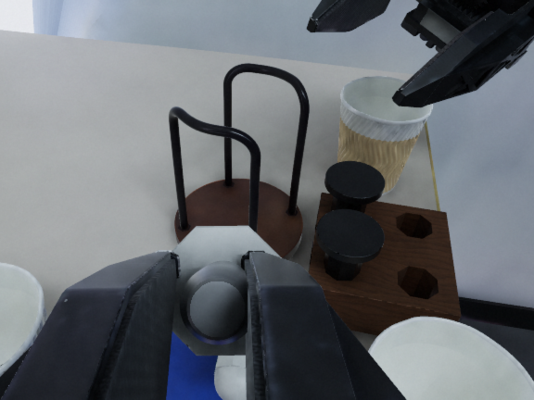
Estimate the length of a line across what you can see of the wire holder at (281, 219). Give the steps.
Actual span: about 9.6 cm
Endpoints: (172, 156), (302, 163)
Span in pixels = sqrt((302 - 172)^2 + (163 - 156)^2) = 130 px
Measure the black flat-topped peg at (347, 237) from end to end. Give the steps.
Actual span: about 4.2 cm
Endpoints: (323, 261), (370, 216)
Span in pixels = sqrt((370 - 323)^2 + (261 - 216)^2) = 65 px
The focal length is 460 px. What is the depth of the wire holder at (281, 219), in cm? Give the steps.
Depth = focal length * actual span / span in pixels = 460 * 9.6 / 130 = 34.0 cm
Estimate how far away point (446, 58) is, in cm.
15.3
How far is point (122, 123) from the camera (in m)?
0.490
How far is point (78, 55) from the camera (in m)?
0.613
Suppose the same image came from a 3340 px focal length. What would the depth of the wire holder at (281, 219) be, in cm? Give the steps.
Depth = focal length * actual span / span in pixels = 3340 * 9.6 / 130 = 246.6 cm
